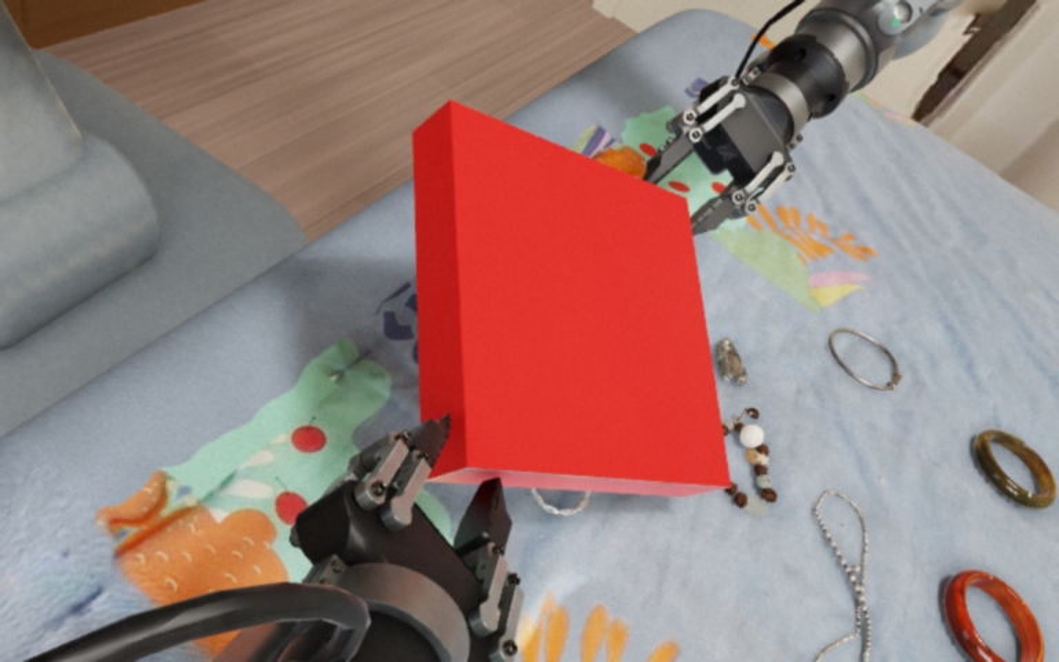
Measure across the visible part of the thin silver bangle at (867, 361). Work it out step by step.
True span ≈ 7.2 cm
Endpoints: (831, 332), (897, 385)
Apparent span = √((897 - 831)² + (385 - 332)²) = 85 px
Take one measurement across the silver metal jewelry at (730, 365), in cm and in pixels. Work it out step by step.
True span ≈ 3.9 cm
Endpoints: (720, 340), (737, 383)
Apparent span = √((737 - 720)² + (383 - 340)²) = 46 px
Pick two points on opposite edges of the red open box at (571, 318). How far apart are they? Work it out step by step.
True span ≈ 20.6 cm
Endpoints: (567, 149), (576, 490)
Apparent span = √((576 - 567)² + (490 - 149)²) = 341 px
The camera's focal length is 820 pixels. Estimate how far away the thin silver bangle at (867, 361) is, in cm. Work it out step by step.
Distance from the camera = focal length × true span / apparent span = 820 × 7.2 / 85 = 69.5 cm
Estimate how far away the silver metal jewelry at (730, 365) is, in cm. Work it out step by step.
Distance from the camera = focal length × true span / apparent span = 820 × 3.9 / 46 = 69.5 cm
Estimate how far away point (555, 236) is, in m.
0.47
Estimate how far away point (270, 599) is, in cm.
11.8
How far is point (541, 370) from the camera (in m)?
0.43
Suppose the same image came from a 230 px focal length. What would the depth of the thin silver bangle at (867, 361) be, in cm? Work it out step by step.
Distance from the camera = focal length × true span / apparent span = 230 × 7.2 / 85 = 19.5 cm
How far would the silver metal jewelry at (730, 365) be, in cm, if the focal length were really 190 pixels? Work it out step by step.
Distance from the camera = focal length × true span / apparent span = 190 × 3.9 / 46 = 16.1 cm
